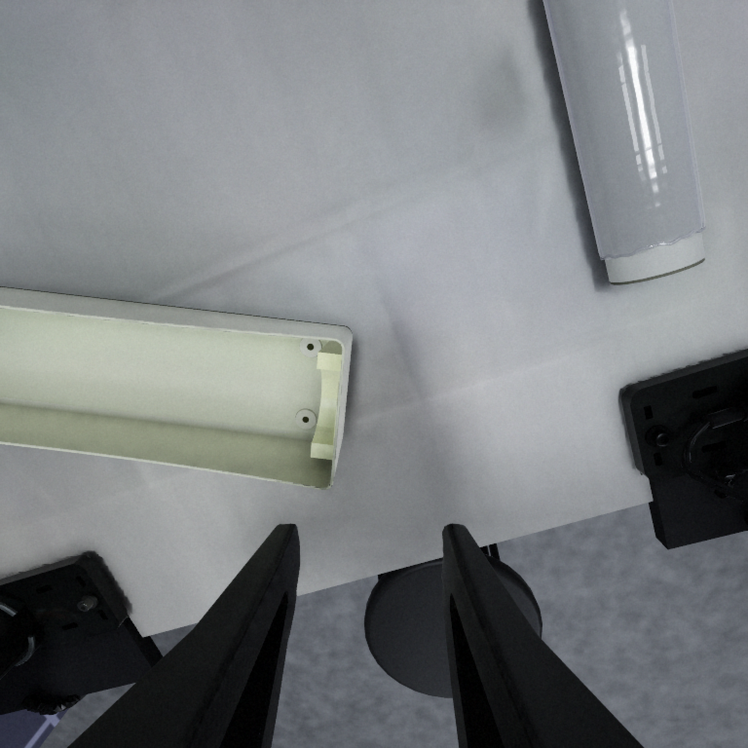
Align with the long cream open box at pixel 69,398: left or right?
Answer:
Left
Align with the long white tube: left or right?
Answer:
Right
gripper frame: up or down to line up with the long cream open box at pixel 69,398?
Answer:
Down
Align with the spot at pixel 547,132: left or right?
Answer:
Right
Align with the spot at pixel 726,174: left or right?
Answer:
Right
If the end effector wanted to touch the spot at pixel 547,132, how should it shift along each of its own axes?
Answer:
9.9 cm right, 10.3 cm up and 19.5 cm forward
